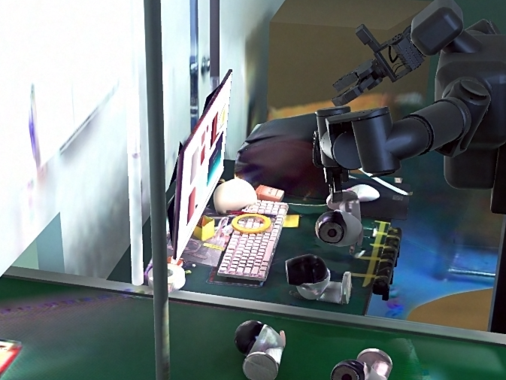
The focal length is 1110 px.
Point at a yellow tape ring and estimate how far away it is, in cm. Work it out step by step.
Position in the image: (262, 218)
Edge pixels: (231, 223), (270, 223)
Size in pixels = 270 - 231 = 39 px
Physical size ≈ 10.5 cm
Depth = focal length * physical size / size in pixels = 1110 * 10.5 / 39 = 298.8 cm
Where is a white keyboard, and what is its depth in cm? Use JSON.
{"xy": [241, 253], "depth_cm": 288.6}
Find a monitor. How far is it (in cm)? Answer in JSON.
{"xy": [191, 160], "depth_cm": 271.5}
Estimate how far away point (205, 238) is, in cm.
300.1
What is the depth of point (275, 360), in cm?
243.3
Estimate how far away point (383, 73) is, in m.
2.97
